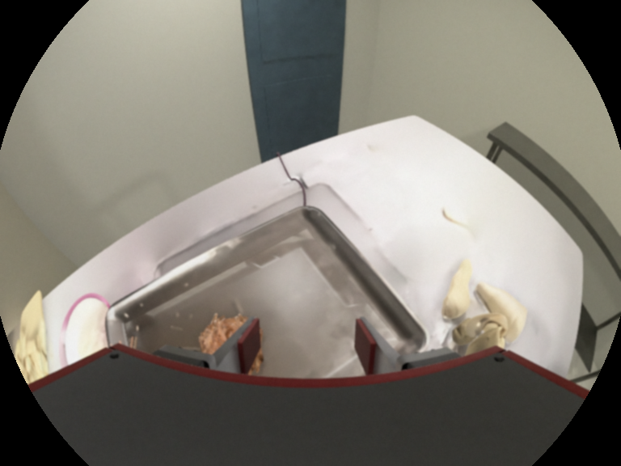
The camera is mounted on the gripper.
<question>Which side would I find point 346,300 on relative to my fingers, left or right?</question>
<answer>right</answer>
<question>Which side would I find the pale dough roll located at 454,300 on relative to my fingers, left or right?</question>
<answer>right</answer>
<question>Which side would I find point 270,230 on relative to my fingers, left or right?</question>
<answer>left</answer>
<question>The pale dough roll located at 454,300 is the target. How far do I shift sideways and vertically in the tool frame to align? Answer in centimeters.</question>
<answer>right: 24.0 cm / down: 3.4 cm</answer>
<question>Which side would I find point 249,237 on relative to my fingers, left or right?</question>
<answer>left</answer>
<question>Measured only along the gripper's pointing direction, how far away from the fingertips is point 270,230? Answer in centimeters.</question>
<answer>about 13.0 cm</answer>
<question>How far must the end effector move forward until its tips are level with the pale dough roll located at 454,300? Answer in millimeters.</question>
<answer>about 158 mm</answer>
